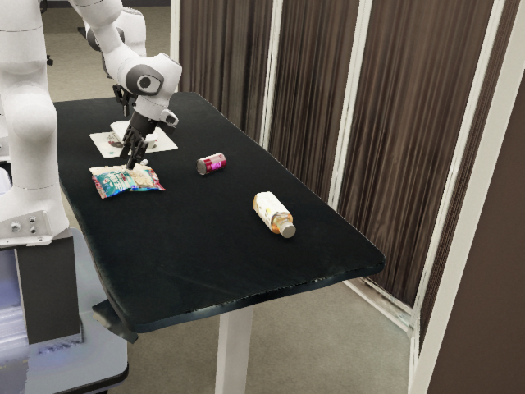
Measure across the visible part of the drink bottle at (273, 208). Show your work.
Physical size ≈ 7.1 cm
Opposite edges: (262, 219), (281, 202)
Apparent size = √((281 − 262)² + (219 − 202)²) = 25 px
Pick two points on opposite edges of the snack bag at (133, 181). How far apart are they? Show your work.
Physical size ≈ 18.6 cm
Opposite edges: (96, 186), (157, 178)
Apparent size = √((157 − 96)² + (186 − 178)²) = 62 px
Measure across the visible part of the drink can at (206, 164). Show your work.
Physical size ≈ 9.9 cm
Opposite edges: (196, 168), (225, 158)
Apparent size = √((225 − 196)² + (168 − 158)²) = 31 px
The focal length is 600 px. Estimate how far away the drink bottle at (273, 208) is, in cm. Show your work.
Depth = focal length × physical size / apparent size = 600 × 7.1 / 25 = 170.4 cm
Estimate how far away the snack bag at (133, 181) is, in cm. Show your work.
Depth = focal length × physical size / apparent size = 600 × 18.6 / 62 = 180.0 cm
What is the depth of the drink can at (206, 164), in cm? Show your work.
Depth = focal length × physical size / apparent size = 600 × 9.9 / 31 = 191.6 cm
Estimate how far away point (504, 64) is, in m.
0.564
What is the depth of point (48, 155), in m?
1.453
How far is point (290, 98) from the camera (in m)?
2.739
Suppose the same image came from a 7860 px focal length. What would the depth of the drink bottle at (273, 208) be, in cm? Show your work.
Depth = focal length × physical size / apparent size = 7860 × 7.1 / 25 = 2232.2 cm
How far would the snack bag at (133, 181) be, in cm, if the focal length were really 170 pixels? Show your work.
Depth = focal length × physical size / apparent size = 170 × 18.6 / 62 = 51.0 cm
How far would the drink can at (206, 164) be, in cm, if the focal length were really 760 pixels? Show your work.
Depth = focal length × physical size / apparent size = 760 × 9.9 / 31 = 242.7 cm
